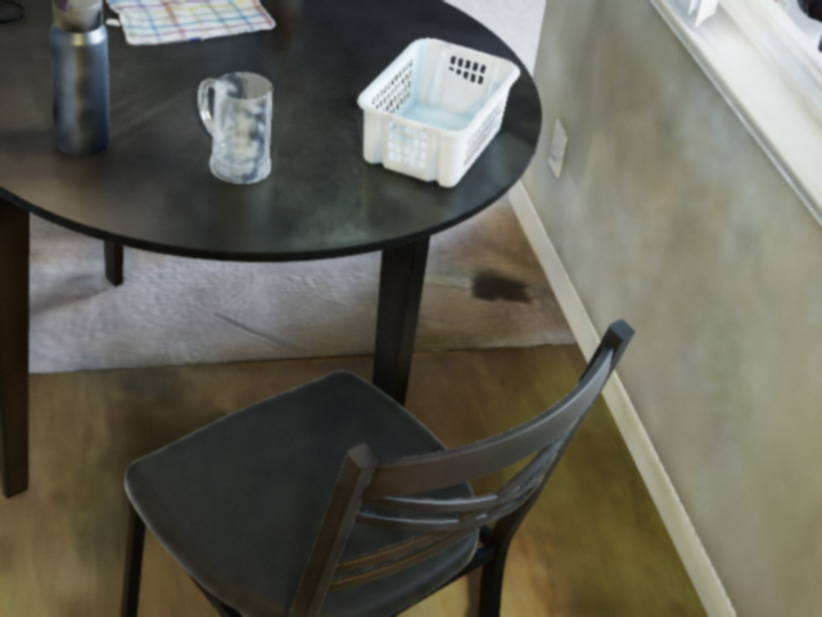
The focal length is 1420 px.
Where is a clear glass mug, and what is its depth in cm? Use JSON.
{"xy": [244, 135], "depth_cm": 218.7}
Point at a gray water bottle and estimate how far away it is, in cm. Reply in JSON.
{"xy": [89, 125], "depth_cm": 221.7}
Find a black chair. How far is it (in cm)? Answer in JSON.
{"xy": [296, 496], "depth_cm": 209.0}
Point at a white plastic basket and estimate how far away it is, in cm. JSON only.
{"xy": [415, 148], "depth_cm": 226.5}
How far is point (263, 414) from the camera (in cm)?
223.4
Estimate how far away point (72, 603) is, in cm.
250.8
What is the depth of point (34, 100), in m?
2.369
